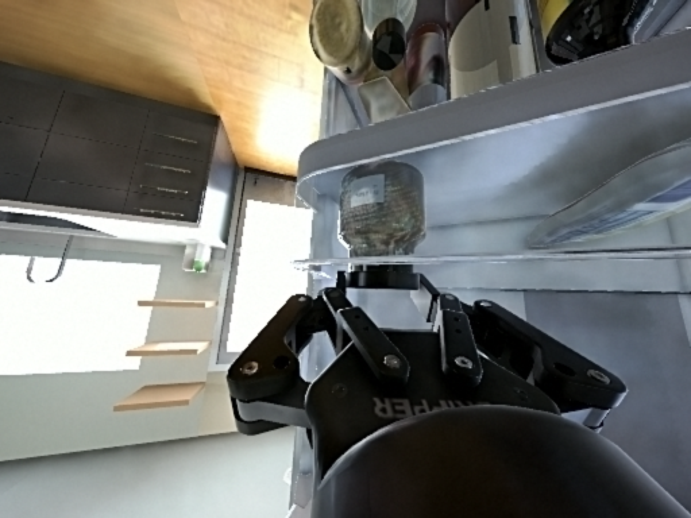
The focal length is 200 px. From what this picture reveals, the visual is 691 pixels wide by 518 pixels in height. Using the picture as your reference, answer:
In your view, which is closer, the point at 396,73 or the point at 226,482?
the point at 396,73

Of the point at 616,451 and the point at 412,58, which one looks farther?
the point at 412,58

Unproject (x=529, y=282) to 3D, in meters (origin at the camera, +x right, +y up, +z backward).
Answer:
(0.219, -0.028, -0.238)

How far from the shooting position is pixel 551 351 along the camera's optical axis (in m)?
0.083

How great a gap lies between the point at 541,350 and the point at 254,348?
0.117 m

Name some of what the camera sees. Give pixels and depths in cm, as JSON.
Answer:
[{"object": "bottle", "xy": [425, 81], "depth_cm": 26.2}, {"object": "jar", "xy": [351, 77], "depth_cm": 25.0}]

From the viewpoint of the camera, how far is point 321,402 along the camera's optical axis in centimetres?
6.2

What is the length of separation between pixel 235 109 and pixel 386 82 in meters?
1.731

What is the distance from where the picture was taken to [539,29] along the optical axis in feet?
0.922

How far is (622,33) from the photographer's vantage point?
0.163 meters

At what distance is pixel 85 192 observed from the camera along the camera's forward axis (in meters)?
1.205

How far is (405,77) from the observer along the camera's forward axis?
0.944ft

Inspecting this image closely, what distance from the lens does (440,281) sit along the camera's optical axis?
0.281 meters

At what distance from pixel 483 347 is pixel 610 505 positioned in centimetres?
10.1

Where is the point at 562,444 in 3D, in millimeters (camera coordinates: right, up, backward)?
(35, -30, -32)

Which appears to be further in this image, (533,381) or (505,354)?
(505,354)

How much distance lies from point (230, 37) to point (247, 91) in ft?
0.937

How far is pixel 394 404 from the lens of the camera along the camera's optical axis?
0.205ft
